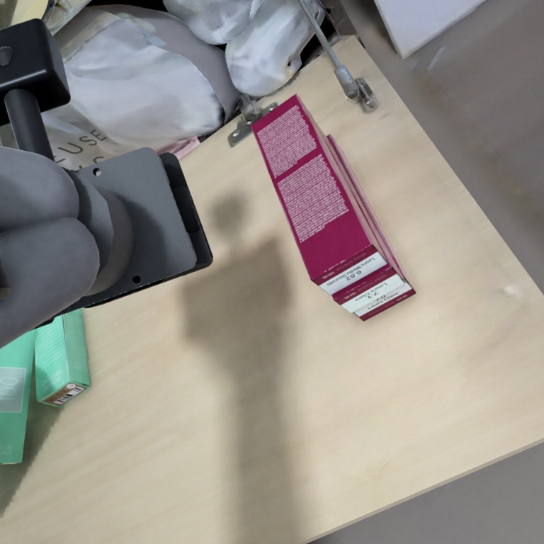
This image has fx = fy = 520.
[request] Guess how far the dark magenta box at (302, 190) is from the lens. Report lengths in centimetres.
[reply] It's roughly 38.4 cm from the lens.
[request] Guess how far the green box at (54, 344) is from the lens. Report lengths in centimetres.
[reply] It's roughly 56.1 cm from the lens.
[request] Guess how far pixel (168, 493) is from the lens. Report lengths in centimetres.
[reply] It's roughly 44.2 cm from the lens.
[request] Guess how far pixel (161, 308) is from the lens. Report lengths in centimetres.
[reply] It's roughly 54.1 cm from the lens.
